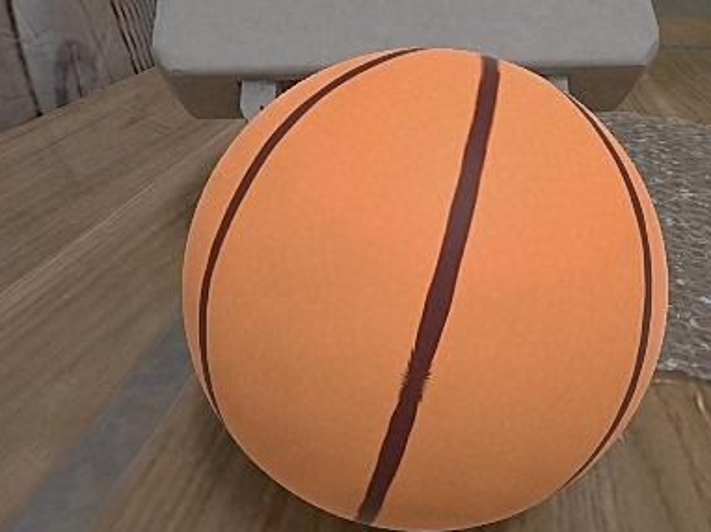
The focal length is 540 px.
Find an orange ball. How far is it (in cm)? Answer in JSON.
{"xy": [479, 237], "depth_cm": 8.4}
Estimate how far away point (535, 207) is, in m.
0.087
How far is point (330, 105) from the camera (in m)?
0.098
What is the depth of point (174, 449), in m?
0.173
